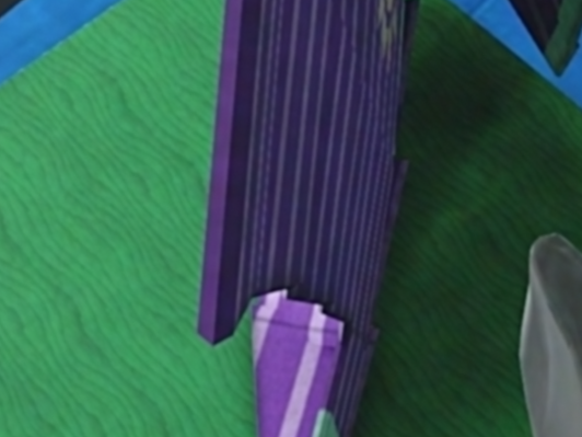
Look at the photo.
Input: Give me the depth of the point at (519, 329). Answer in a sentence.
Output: Seen from the camera, the point at (519, 329) lies at a depth of 485 mm.
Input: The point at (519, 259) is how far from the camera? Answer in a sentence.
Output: The z-distance from the camera to the point at (519, 259) is 500 mm.
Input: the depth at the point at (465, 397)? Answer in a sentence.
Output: From where the picture was taken, the point at (465, 397) is about 475 mm away.
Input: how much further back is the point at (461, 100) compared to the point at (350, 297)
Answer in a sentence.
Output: Along the optical axis, the point at (461, 100) is offset behind the point at (350, 297) by 157 mm.
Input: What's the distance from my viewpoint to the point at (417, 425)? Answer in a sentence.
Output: Seen from the camera, the point at (417, 425) lies at a depth of 473 mm.
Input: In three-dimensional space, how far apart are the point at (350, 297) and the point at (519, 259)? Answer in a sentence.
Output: The point at (519, 259) lies at a distance from the point at (350, 297) of about 143 mm.
